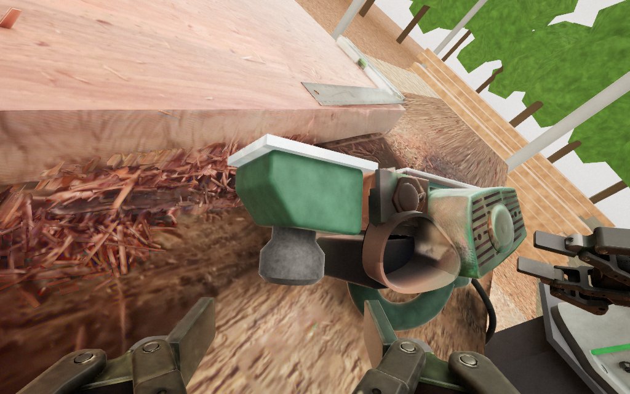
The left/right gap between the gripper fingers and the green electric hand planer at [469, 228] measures 134 millimeters right.
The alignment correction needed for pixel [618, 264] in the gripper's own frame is 335 millimeters right and 28 millimeters down.
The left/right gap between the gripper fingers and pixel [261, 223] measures 35 millimeters left.
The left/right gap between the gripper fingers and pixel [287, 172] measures 6 millimeters left.
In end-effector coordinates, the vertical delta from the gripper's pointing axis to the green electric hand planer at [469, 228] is 27 millimeters up.
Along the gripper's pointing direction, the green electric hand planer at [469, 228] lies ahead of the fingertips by 73 millimeters.
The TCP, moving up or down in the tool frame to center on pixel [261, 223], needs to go 25 millimeters up.
